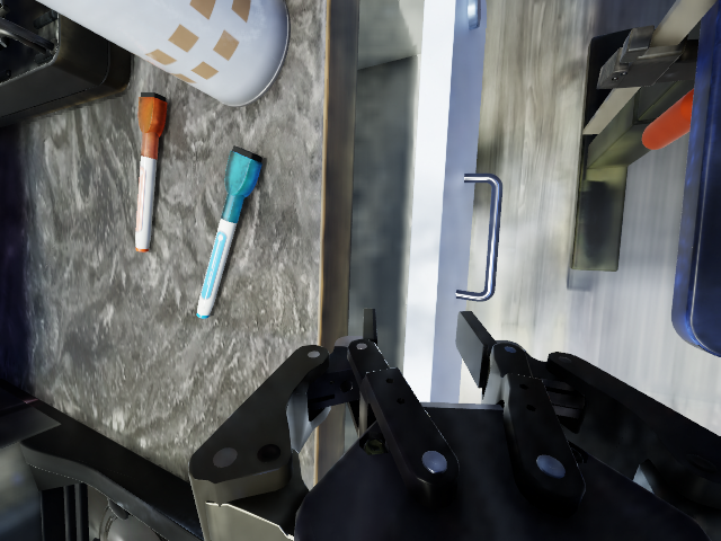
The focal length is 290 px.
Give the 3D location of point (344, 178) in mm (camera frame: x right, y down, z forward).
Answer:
(-11, -59, 189)

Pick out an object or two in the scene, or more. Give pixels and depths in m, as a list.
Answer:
- blue marker (234, 201): 0.186 m
- orange marker (140, 238): 0.233 m

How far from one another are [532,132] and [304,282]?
3.139 feet

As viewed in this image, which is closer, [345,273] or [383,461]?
[383,461]

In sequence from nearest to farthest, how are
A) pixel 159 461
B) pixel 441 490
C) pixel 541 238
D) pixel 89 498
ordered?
pixel 441 490 → pixel 159 461 → pixel 89 498 → pixel 541 238

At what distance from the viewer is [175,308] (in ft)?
0.76

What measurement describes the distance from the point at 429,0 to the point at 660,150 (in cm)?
92.1

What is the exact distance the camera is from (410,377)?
0.20 metres

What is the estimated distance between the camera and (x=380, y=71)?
343 millimetres

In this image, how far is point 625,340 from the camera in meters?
0.79

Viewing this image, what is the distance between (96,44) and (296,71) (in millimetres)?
170

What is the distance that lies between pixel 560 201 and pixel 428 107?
0.84 m

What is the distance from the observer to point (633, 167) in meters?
0.77

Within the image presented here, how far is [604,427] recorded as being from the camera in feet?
0.31

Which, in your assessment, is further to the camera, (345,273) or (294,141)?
(345,273)

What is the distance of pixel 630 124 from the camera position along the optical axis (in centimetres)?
47.3

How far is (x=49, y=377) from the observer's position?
33.7 centimetres

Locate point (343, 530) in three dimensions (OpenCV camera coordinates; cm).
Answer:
(-0.3, 5.1, 5.7)
